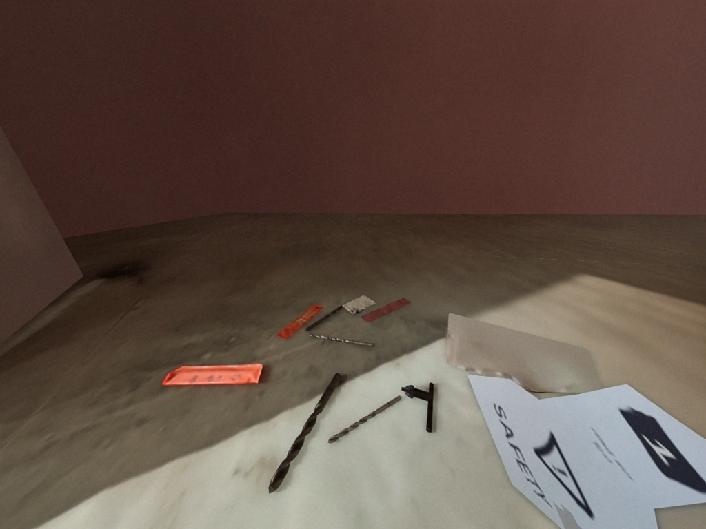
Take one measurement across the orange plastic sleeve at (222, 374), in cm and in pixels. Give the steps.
True size ≈ 12.8 cm
Opposite edges: (166, 376), (260, 373)
Size in pixels = √((260 − 166)² + (376 − 373)²) = 94 px
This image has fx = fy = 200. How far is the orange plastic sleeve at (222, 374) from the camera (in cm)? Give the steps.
Depth = focal length × true size / size in pixels = 200 × 12.8 / 94 = 27.2 cm
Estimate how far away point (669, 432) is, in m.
0.20
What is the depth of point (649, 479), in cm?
16.9
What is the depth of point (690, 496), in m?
0.16
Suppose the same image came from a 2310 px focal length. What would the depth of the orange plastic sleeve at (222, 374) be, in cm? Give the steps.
Depth = focal length × true size / size in pixels = 2310 × 12.8 / 94 = 314.6 cm
